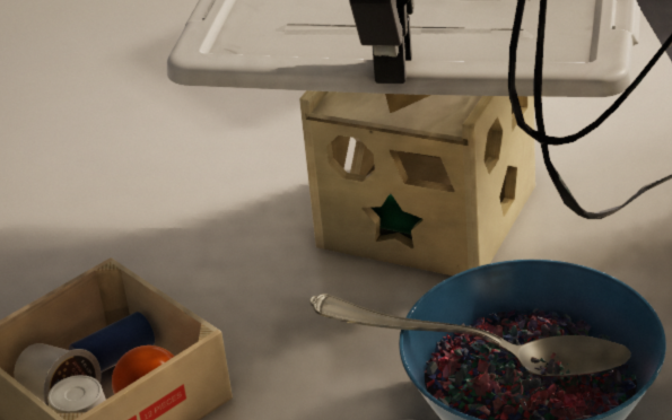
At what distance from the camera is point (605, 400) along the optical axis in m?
0.981

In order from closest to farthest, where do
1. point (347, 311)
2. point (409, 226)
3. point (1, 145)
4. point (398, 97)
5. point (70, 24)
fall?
point (347, 311) < point (409, 226) < point (398, 97) < point (1, 145) < point (70, 24)

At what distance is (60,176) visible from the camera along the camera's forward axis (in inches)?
52.86

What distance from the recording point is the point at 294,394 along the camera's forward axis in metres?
1.079

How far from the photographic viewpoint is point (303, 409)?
3.495 feet

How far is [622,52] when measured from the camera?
1060 millimetres

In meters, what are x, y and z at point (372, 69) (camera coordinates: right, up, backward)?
(0.026, 0.100, -1.070)

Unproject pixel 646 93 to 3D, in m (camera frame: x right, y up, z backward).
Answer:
(0.283, 0.107, -1.377)

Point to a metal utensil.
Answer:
(582, 357)

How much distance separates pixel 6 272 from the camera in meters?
1.230

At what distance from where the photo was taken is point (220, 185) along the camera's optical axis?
4.296ft

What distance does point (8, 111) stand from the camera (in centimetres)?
144.7

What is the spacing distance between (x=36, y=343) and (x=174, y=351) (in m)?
0.100

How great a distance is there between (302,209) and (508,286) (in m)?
0.249

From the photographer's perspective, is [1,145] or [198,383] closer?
[198,383]

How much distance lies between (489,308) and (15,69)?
2.127 feet

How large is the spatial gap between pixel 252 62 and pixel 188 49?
0.181ft

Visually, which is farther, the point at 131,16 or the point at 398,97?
the point at 131,16
